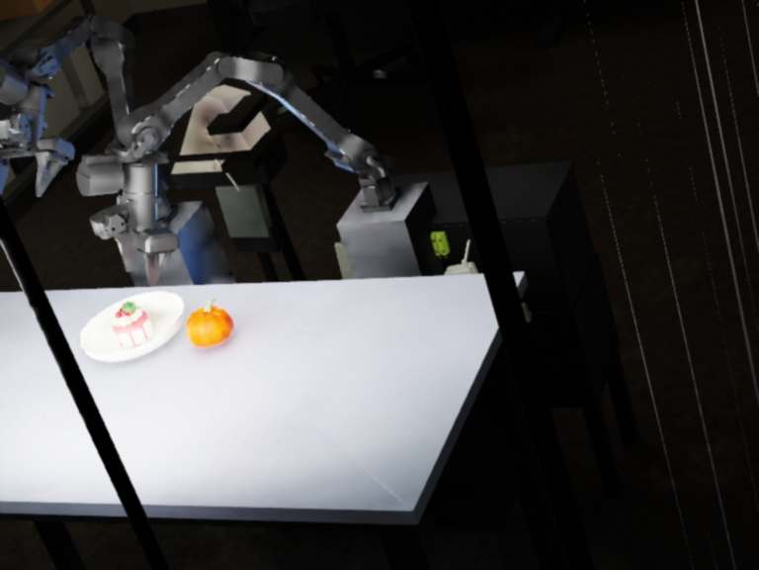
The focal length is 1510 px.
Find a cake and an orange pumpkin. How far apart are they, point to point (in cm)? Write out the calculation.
Cake: pixel (129, 320), depth ~ 260.7 cm
Orange pumpkin: pixel (199, 326), depth ~ 251.5 cm
Gap in the image plane ~ 13.1 cm
Depth gap = 260.7 - 251.5 = 9.2 cm
Distance = sqrt(gap in the image plane**2 + depth gap**2) = sqrt(13.1**2 + 9.2**2) = 16.0 cm
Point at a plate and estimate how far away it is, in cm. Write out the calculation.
Position in the image: (97, 329)
Opposite edges: (85, 351), (183, 302)
Span in the image = sqrt((183 - 85)**2 + (351 - 302)**2) = 110 px
Physical span ~ 19.2 cm
Depth = focal length * physical span / span in the image = 1510 * 19.2 / 110 = 263.6 cm
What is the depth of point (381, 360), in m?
2.362
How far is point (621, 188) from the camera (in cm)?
421.9
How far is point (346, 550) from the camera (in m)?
3.195
